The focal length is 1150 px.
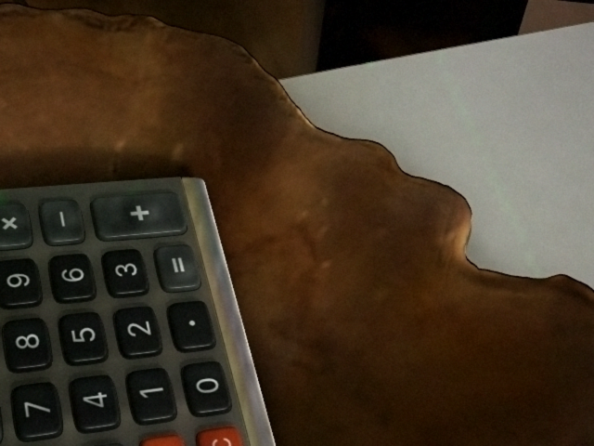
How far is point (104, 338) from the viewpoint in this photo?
287mm

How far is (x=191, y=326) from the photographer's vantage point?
0.29 metres

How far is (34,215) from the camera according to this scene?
0.31m

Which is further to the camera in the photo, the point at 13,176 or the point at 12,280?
the point at 13,176

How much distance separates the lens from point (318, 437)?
0.29m

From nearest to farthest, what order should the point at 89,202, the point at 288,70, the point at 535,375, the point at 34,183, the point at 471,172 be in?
the point at 535,375, the point at 89,202, the point at 34,183, the point at 471,172, the point at 288,70

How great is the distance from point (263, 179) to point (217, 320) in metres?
0.05

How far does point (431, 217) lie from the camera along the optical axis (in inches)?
12.23

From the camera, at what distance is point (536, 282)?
29.6cm

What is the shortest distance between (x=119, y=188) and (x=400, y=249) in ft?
0.26

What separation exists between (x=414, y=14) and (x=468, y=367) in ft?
1.11

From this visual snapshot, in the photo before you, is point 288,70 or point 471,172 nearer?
point 471,172

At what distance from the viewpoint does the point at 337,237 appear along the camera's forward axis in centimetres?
31.7

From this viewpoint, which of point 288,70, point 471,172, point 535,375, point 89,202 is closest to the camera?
point 535,375

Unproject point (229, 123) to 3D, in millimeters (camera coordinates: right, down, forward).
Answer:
(-20, -29, 338)

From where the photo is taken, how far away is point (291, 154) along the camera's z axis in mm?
327

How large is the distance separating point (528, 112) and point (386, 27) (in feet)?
0.67

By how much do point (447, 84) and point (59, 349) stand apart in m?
0.19

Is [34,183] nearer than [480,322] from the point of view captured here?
No

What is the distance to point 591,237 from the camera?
36.9 centimetres

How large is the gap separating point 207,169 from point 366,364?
7.8cm

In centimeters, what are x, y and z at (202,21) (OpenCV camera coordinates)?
(-13.0, -27.8, 158.6)

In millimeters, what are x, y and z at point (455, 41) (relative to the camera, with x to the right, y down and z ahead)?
(84, -96, 605)
